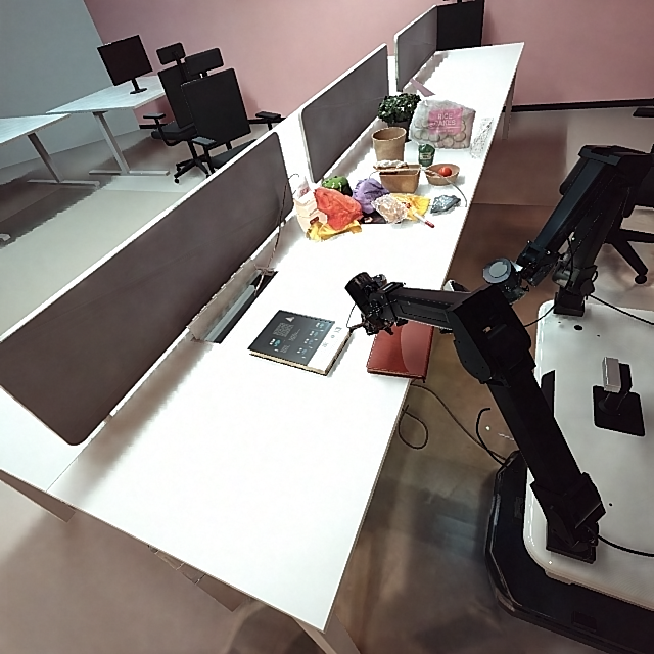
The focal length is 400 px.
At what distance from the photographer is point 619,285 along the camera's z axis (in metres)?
2.14

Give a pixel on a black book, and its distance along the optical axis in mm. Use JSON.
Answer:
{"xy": [314, 356], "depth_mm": 1050}

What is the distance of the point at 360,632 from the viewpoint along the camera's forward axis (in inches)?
48.71

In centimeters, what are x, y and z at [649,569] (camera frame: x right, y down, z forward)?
(50.5, 38.0, 62.6)

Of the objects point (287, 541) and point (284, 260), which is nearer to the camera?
point (287, 541)

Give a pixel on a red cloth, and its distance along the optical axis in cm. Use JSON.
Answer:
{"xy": [340, 209], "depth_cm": 151.8}

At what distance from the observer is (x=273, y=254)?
4.920 ft

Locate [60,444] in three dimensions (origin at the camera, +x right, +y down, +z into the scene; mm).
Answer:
(-670, 294, 1005)

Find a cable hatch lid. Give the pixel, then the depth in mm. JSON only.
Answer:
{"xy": [215, 313], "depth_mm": 1275}

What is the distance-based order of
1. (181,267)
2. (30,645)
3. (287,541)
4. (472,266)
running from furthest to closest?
(472,266) > (30,645) > (181,267) > (287,541)

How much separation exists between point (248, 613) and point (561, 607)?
0.95 meters

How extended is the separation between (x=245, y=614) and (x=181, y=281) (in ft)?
3.63

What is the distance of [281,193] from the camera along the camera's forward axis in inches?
62.65

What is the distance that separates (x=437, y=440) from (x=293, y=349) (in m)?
0.90

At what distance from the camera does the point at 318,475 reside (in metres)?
0.83

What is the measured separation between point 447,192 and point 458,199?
0.356 ft

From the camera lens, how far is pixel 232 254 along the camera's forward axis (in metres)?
1.37

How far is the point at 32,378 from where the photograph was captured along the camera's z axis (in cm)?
83.7

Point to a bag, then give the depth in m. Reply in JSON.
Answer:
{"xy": [449, 119], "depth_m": 1.847}

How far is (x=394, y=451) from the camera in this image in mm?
1656

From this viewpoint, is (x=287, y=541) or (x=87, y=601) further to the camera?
(x=87, y=601)
